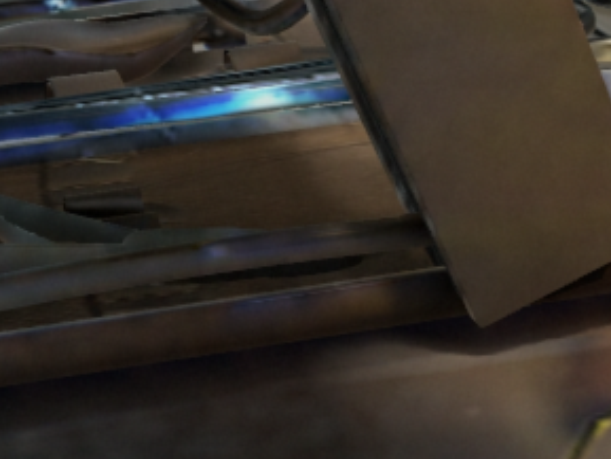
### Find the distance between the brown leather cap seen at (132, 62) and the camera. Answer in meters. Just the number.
0.355

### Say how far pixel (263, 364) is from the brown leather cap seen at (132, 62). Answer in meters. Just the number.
0.123

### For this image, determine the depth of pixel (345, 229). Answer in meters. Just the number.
0.239

